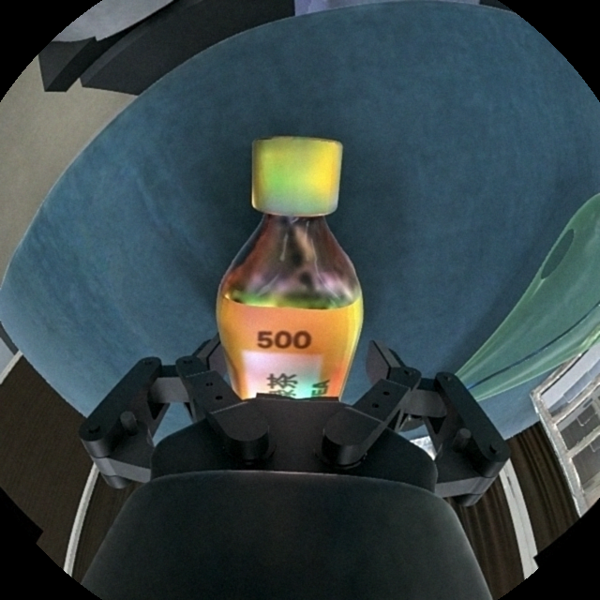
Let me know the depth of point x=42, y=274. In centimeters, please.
13.8 cm.
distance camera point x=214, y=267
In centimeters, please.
14.1 cm.
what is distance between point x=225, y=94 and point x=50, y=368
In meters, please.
0.414 m.
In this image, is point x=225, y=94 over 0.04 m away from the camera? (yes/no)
Yes.
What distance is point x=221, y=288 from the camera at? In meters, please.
0.092 m.
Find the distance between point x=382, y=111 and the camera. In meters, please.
0.092 m.
